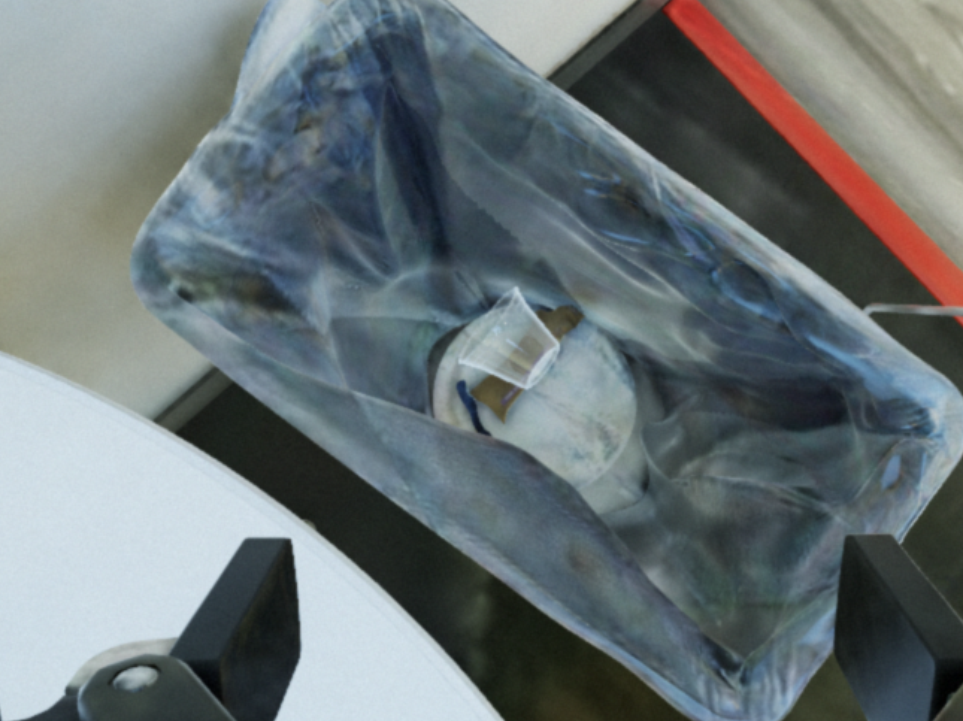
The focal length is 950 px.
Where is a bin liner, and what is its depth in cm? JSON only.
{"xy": [330, 150], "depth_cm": 64.3}
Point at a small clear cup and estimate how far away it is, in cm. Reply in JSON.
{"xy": [506, 347], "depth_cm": 91.8}
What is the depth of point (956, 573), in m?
1.390
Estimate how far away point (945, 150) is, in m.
1.461
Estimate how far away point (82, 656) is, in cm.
28.3
